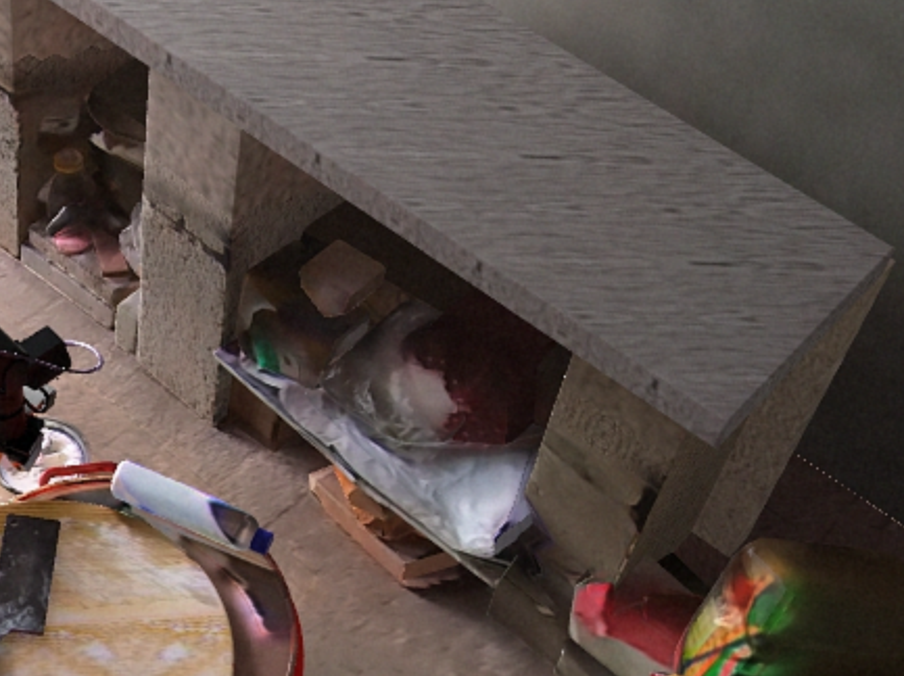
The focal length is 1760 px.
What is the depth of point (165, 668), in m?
2.103
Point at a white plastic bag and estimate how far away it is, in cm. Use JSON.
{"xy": [474, 510], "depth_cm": 265.9}
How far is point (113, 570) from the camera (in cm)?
218.3
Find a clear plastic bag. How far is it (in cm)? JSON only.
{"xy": [385, 372], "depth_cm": 272.3}
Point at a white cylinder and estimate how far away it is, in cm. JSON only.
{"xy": [170, 508], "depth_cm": 222.3}
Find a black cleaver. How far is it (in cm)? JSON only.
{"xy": [5, 616], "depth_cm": 211.9}
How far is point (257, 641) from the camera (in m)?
2.160
